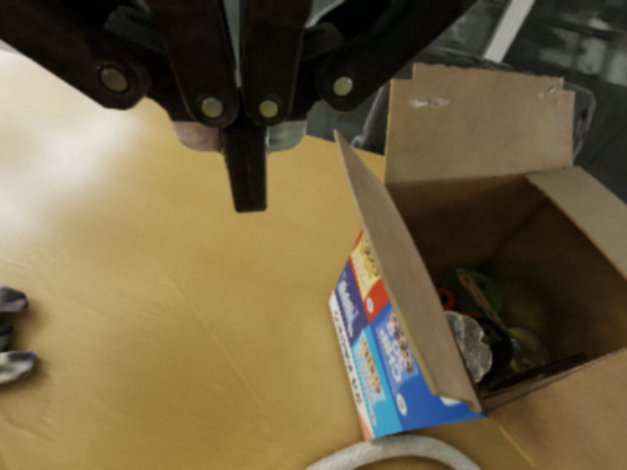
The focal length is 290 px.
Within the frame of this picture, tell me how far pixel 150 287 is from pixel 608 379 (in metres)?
0.463

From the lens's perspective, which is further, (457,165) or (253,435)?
(253,435)

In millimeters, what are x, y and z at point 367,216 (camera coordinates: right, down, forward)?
(27, -9, 142)

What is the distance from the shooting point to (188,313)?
390 mm

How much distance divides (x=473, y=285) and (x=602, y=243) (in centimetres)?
16.5

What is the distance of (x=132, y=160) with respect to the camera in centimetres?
58.4

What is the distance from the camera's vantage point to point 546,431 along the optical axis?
127mm

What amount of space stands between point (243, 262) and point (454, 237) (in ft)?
0.994

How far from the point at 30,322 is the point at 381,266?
0.457 m

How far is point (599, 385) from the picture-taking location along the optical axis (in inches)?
5.72

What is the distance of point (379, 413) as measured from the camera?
26.6cm

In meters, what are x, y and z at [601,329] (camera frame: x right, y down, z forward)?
(0.288, 0.095, 0.282)

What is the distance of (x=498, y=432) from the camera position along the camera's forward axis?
33.3cm

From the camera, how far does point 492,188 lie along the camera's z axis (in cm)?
28.6

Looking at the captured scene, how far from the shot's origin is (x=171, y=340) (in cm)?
36.5

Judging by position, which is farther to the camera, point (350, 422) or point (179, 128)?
point (350, 422)

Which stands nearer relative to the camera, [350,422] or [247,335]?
[350,422]
